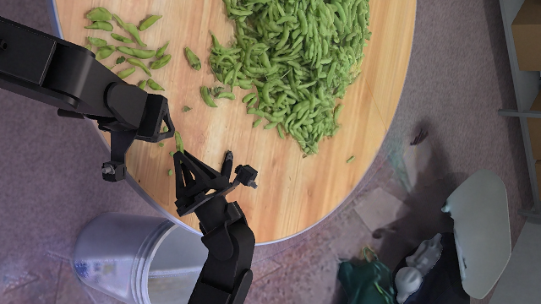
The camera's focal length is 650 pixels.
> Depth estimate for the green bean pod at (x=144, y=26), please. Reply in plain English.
I'd say 1110 mm.
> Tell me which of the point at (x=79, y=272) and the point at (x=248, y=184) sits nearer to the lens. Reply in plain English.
The point at (x=248, y=184) is closest.
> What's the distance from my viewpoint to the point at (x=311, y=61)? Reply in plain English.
Close to 1381 mm.
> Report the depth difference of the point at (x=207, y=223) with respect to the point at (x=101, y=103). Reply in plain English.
216 mm, approximately.
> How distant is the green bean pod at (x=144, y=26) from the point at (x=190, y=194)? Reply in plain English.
It comes to 298 mm.
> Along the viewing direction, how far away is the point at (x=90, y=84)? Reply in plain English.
I'd say 836 mm.
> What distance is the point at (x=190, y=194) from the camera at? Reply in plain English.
Its depth is about 1081 mm.
